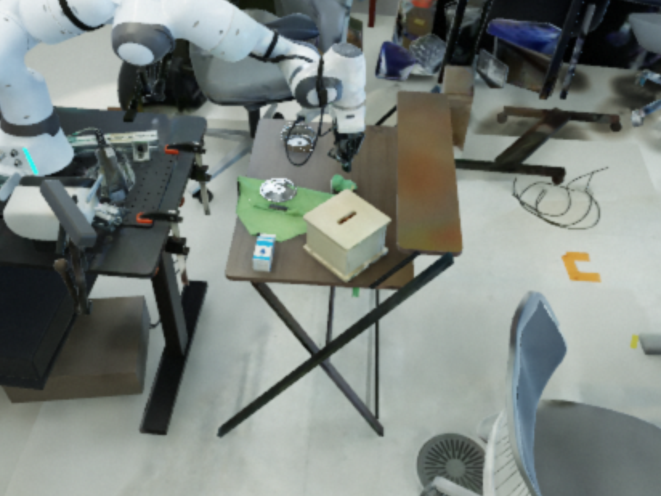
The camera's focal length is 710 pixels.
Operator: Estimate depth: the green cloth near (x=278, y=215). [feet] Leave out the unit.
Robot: 6.0
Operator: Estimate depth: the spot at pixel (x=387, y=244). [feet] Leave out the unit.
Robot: 5.8
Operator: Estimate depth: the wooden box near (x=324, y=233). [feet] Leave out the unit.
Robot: 5.3
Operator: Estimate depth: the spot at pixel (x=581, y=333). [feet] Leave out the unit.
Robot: 8.1
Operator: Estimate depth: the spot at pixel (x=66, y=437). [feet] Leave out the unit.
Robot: 7.1
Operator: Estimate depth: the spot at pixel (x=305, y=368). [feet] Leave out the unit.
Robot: 6.2
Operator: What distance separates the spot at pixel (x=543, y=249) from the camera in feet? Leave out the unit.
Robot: 9.0
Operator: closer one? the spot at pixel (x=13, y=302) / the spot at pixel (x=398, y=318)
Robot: spot at pixel (x=13, y=302)
